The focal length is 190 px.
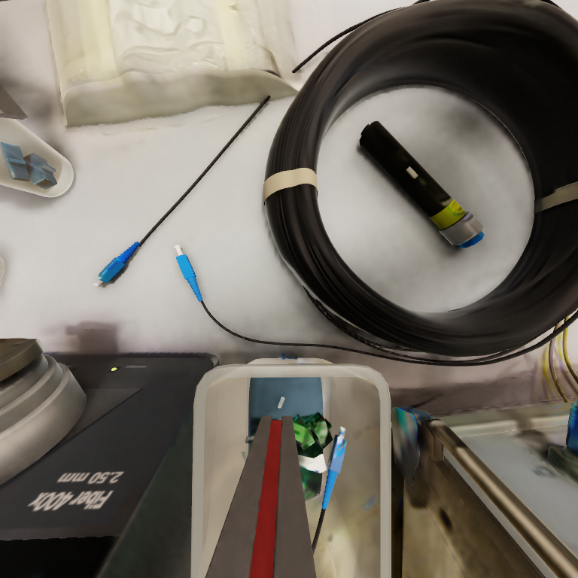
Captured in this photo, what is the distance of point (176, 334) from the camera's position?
18.6 centimetres

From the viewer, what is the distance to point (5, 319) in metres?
0.181

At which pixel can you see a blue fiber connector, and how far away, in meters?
(187,272), 0.178 meters

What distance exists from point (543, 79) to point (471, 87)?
51 mm

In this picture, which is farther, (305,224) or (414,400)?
(414,400)

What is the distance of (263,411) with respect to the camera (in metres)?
0.168

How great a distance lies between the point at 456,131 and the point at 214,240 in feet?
0.932

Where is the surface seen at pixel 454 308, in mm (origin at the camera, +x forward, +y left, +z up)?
(197, -176, -20)

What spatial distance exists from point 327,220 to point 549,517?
8.80 inches

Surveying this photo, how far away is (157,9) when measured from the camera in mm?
158

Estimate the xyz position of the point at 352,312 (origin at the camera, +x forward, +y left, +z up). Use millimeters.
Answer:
(154, -52, -20)

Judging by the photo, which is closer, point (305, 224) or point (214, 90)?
point (305, 224)

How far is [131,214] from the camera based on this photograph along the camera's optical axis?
18.7 cm

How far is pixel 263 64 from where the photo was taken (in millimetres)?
167

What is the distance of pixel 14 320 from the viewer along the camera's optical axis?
181mm

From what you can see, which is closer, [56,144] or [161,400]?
[161,400]

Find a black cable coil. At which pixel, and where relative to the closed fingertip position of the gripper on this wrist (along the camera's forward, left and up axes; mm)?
[431,39], offset (78, -129, 285)

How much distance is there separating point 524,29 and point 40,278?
484 mm

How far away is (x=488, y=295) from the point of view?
0.193m

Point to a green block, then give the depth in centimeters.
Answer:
(323, 433), 17.1 centimeters
